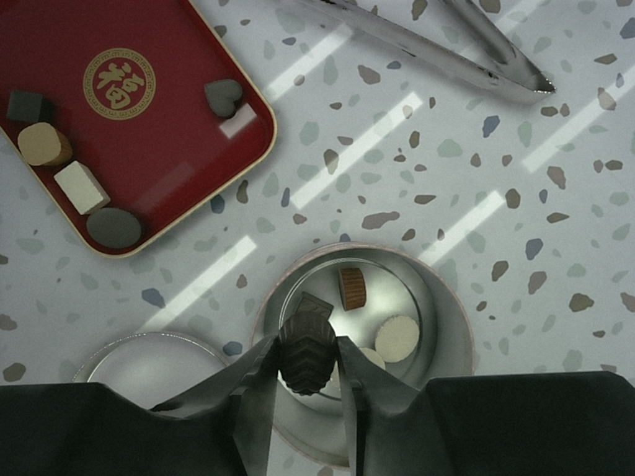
Determine whether the dark chocolate at column 111, row 235 is narrower than 0.06 m. Answer yes or no.
=> yes
From the camera, how far is the cream chocolate at column 75, row 183? Use meters.
=> ~0.24 m
Please work out how wide the white oval chocolate at column 404, row 337 is. Use meters.
=> ~0.03 m
Find the distance between the white oval chocolate at column 404, row 337 and the camera. Use meters.
=> ~0.23 m
I'd like the real length of the dark chocolate at column 111, row 235, please. Use meters.
=> ~0.04 m
